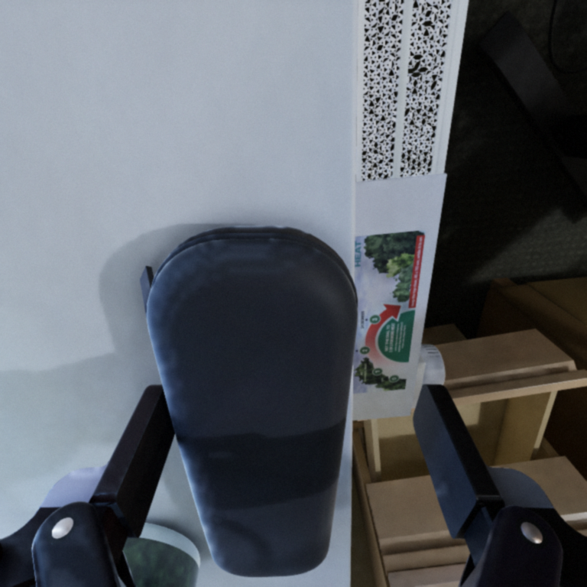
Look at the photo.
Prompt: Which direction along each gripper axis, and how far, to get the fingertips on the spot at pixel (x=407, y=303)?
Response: In the end effector's own frame, reaching the spot at pixel (x=407, y=303) takes a move of 0.116 m right, 0.085 m down and 0.181 m forward.

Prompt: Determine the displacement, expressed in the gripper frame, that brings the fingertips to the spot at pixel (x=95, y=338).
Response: 0.081 m left, 0.010 m up and 0.009 m forward from the fingertips.

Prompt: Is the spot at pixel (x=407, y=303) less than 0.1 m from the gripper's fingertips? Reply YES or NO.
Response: NO

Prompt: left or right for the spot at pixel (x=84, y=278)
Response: Easy: left.

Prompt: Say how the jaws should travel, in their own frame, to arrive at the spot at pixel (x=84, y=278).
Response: Measured from the fingertips in the gripper's frame, the spot at pixel (x=84, y=278) lies 0.076 m left, 0.038 m up and 0.010 m forward.

